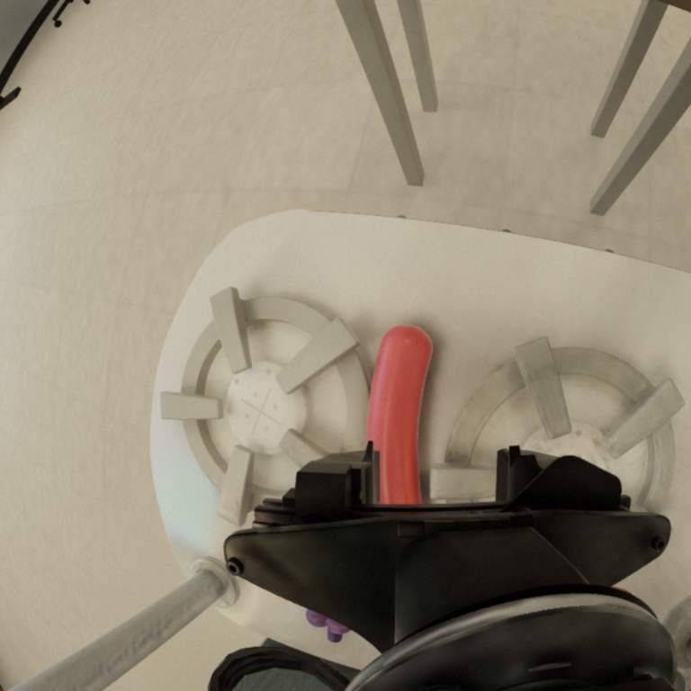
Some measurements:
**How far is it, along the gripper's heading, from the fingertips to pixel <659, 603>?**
Approx. 43mm

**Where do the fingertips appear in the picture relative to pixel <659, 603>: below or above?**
Above

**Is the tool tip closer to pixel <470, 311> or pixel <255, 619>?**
Pixel <470, 311>

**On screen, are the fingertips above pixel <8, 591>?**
Yes

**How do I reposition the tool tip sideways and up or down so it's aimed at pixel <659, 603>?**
151mm right and 112mm down

